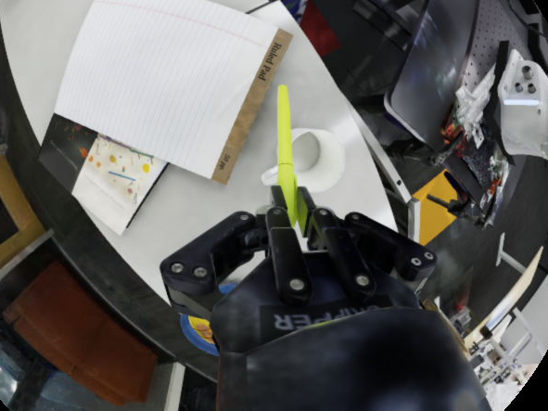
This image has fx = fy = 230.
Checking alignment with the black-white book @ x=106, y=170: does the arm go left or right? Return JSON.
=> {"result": "left"}
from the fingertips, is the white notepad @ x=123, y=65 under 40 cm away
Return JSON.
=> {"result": true}
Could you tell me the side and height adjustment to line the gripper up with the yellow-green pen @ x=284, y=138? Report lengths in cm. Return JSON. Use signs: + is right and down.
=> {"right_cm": -0.1, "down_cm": -4.0}
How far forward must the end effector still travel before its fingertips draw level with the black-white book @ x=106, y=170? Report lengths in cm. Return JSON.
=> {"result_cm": 11.9}
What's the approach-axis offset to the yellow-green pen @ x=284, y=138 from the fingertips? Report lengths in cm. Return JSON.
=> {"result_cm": 2.5}
